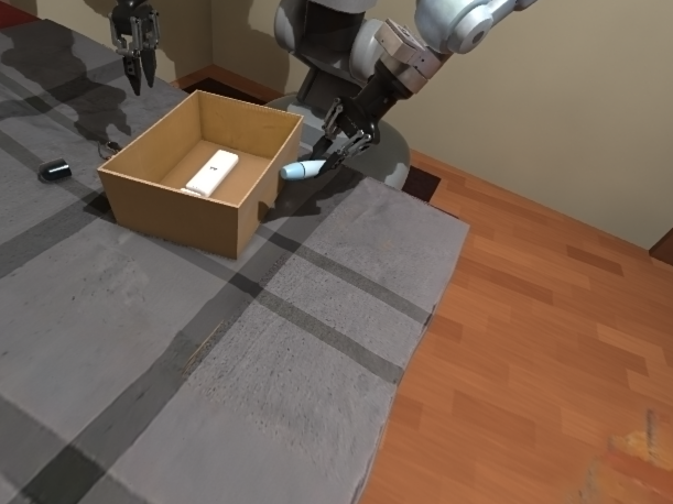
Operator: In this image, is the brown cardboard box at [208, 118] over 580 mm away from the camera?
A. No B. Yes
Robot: B
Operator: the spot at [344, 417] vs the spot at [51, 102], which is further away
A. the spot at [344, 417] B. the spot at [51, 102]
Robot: B
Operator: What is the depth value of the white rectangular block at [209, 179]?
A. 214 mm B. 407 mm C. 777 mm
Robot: C
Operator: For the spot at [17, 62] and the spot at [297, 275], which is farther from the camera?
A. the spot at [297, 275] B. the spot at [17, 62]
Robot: B
